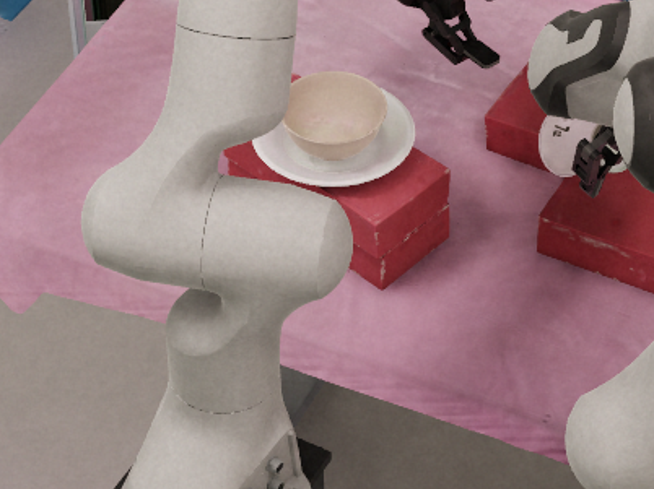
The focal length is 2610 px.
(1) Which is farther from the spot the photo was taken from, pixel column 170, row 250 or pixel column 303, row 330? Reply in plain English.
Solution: Of pixel column 170, row 250 and pixel column 303, row 330, the one with the larger depth is pixel column 303, row 330.
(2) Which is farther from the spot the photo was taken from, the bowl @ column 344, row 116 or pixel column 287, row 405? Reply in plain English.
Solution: Of the bowl @ column 344, row 116 and pixel column 287, row 405, the one with the larger depth is pixel column 287, row 405.
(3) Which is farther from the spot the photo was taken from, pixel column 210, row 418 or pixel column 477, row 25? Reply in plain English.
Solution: Of pixel column 210, row 418 and pixel column 477, row 25, the one with the larger depth is pixel column 477, row 25.
